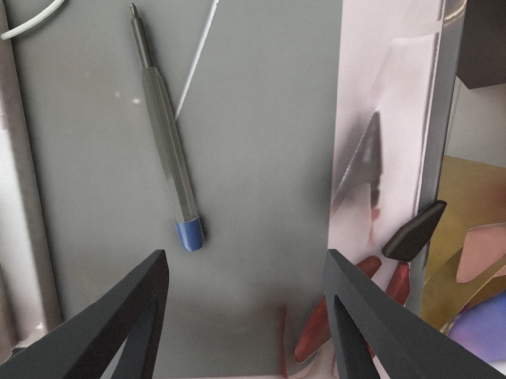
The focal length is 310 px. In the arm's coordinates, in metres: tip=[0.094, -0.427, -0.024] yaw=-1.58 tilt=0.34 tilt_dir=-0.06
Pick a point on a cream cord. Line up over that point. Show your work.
Cream cord: at (32, 22)
Where the gripper would land: (244, 206)
Error right in the image ≈ -0.098 m
Error up in the image ≈ 0.091 m
Image right, in the arm's axes = (cos(yaw), sin(yaw)) = (cos(-1.58), sin(-1.58)) = (-0.009, -1.000)
Image up, in the arm's axes = (-sin(yaw), cos(yaw)) = (1.000, -0.009)
Move = error right * image right + error up * image up = -0.098 * (-0.009, -1.000) + 0.091 * (1.000, -0.009) = (0.092, 0.097) m
Target = tip + move = (0.094, -0.427) + (0.092, 0.097) = (0.186, -0.330) m
Distance to move = sqrt(0.092^2 + 0.097^2) = 0.134 m
Lined up to begin with (within 0.02 m)? 0.134 >= 0.02, so no
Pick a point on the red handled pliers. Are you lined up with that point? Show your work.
Red handled pliers: at (404, 253)
Where the gripper would land: (244, 206)
Error right in the image ≈ 0.090 m
Error up in the image ≈ -0.025 m
Image right, in the arm's axes = (cos(yaw), sin(yaw)) = (cos(-1.58), sin(-1.58)) = (-0.009, -1.000)
Image up, in the arm's axes = (-sin(yaw), cos(yaw)) = (1.000, -0.009)
Move = error right * image right + error up * image up = 0.090 * (-0.009, -1.000) + (-0.025) * (1.000, -0.009) = (-0.026, -0.090) m
Target = tip + move = (0.094, -0.427) + (-0.026, -0.090) = (0.068, -0.517) m
Distance to move = sqrt((-0.026)^2 + (-0.090)^2) = 0.094 m
Lined up (within 0.02 m)? 0.094 >= 0.02, so no
